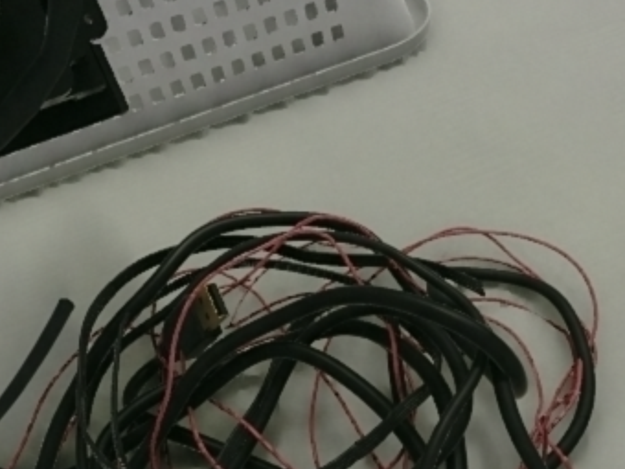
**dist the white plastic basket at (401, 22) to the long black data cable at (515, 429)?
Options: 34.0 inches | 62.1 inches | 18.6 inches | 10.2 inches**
10.2 inches

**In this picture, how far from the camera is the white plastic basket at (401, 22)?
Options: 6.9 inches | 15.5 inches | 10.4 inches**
15.5 inches

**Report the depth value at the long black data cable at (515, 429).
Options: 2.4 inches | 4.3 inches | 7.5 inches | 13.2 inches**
7.5 inches

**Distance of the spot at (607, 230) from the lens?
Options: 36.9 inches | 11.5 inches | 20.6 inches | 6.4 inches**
11.5 inches

